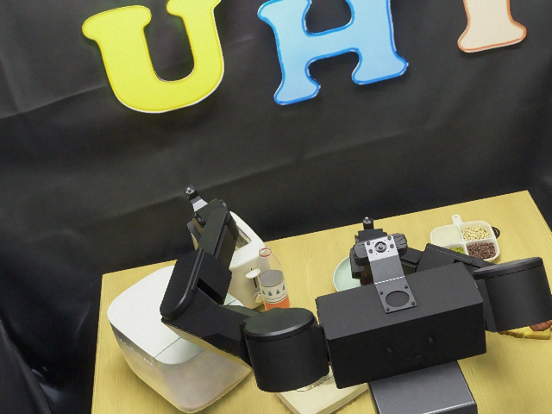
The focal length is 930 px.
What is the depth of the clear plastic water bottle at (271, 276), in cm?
221.8
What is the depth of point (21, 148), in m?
2.303
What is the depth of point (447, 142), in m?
2.548
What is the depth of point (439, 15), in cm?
238.2
